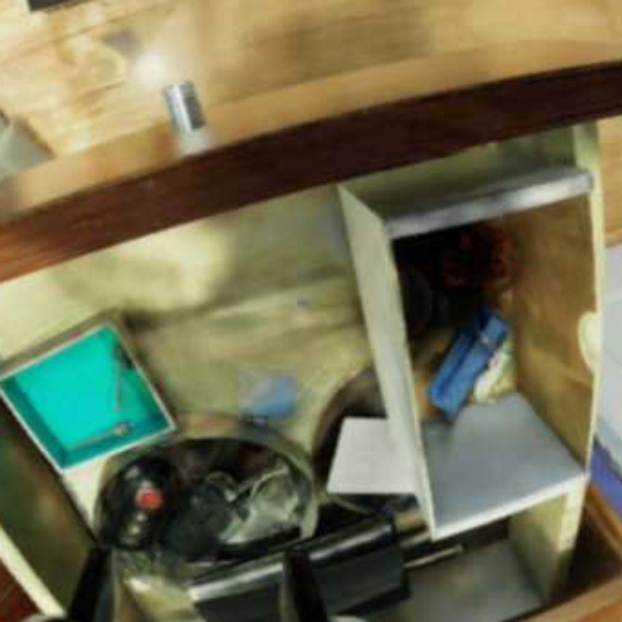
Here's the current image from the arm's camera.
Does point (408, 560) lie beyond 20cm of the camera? Yes.
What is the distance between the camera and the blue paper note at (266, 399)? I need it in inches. 12in.
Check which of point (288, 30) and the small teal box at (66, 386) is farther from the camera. Point (288, 30).
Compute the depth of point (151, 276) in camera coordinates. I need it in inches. 10in.
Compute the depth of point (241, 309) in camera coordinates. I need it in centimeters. 27cm.
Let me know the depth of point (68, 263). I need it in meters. 0.25m.
